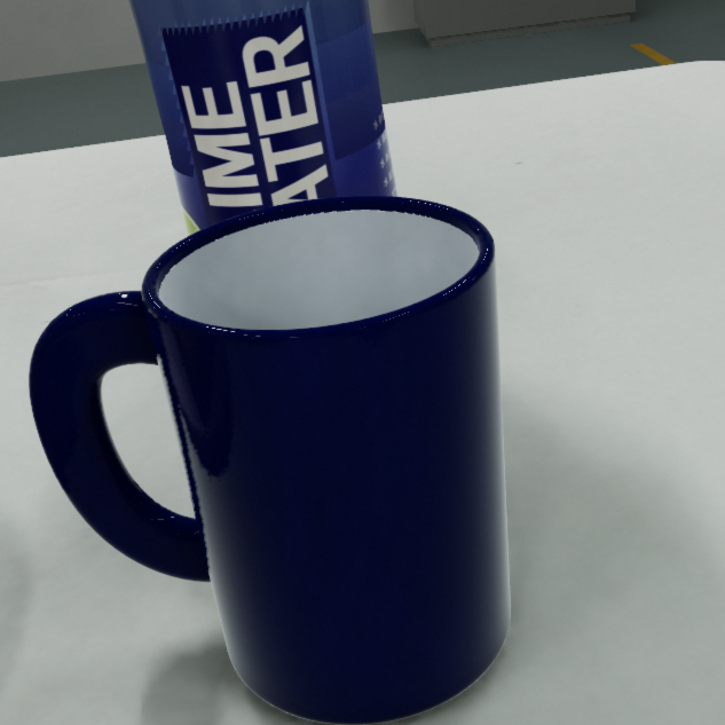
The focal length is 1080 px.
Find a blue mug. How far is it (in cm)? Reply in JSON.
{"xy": [307, 330], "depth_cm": 18.6}
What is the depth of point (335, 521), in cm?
20.4
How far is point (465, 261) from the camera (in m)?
0.230
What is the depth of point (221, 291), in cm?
24.4
